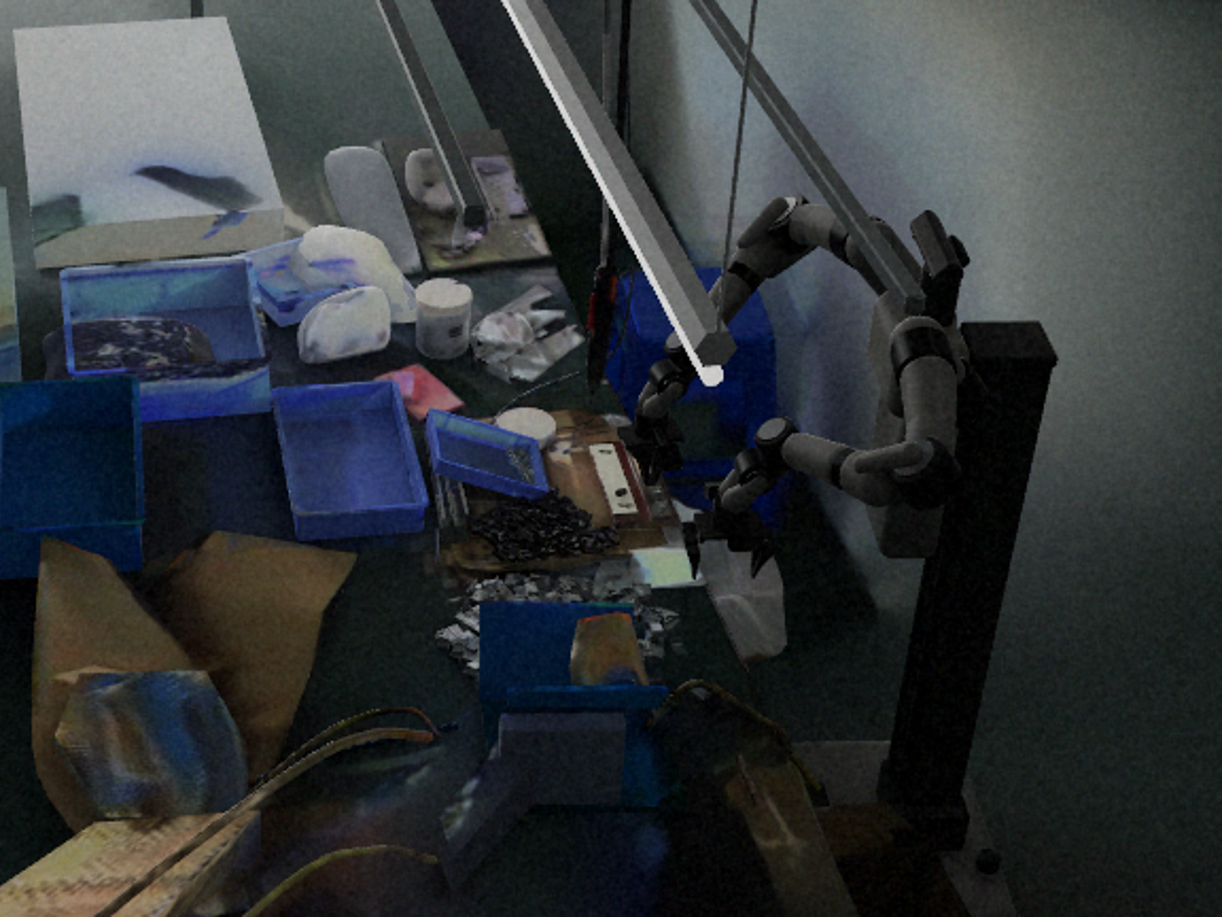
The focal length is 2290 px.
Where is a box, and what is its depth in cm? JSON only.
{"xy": [548, 735], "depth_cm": 328.6}
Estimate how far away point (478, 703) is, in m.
3.569
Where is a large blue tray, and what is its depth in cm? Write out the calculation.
Location: (338, 438)
Edge pixels: (284, 471), (415, 447)
Size in pixels = √((415 - 284)² + (471 - 447)²) = 133 px
Actual size ≈ 23.8 cm
Depth = focal length · actual size / size in pixels = 2290 · 23.8 / 133 = 409.8 cm
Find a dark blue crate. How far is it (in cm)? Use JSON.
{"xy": [94, 451], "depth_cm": 410.5}
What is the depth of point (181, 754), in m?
3.353
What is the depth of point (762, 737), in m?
3.515
